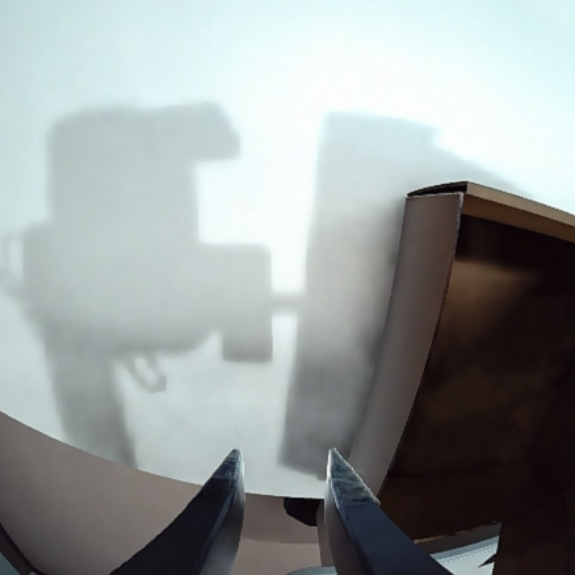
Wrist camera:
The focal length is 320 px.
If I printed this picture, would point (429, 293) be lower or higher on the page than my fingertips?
higher
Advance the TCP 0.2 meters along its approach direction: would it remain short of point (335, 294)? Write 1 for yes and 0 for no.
0
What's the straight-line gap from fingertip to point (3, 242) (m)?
0.235
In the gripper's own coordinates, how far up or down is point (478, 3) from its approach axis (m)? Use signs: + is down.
-0.221
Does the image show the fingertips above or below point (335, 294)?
below
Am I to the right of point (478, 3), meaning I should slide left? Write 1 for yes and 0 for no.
0
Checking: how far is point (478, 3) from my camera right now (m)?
0.142
